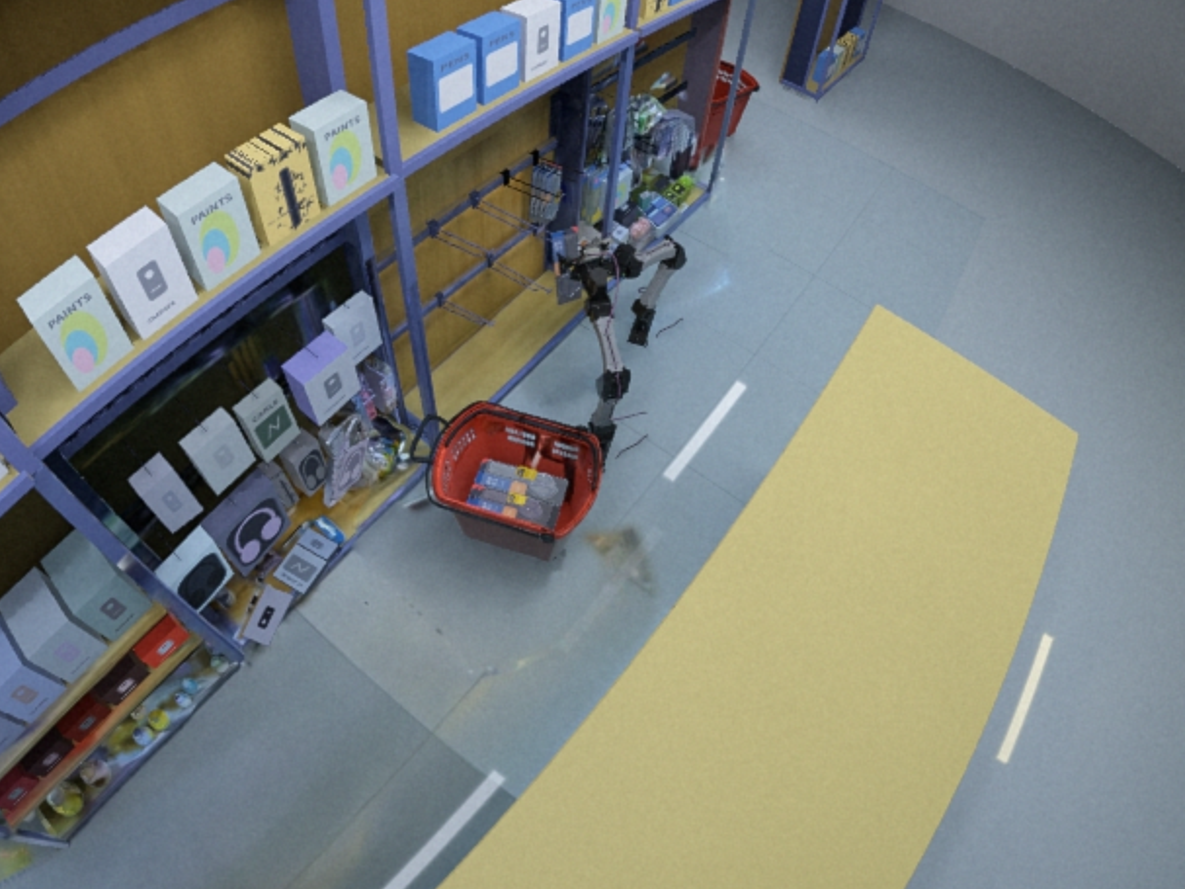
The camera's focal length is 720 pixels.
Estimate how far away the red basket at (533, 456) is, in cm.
237.0
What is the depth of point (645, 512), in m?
2.470
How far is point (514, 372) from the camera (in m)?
2.746
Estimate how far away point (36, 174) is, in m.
1.093
